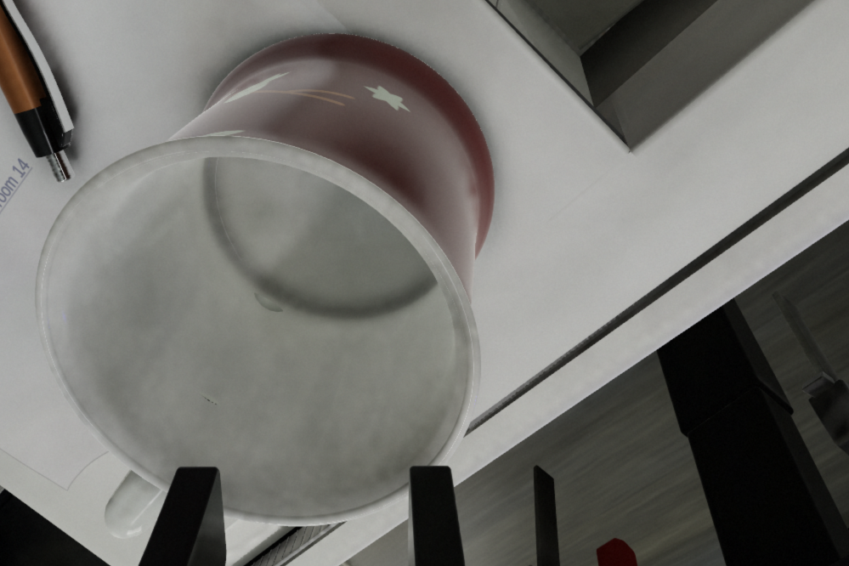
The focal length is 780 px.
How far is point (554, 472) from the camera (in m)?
1.512
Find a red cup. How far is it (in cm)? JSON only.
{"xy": [236, 251], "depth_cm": 24.6}
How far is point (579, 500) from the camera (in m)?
1.532
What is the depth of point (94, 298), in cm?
17.4
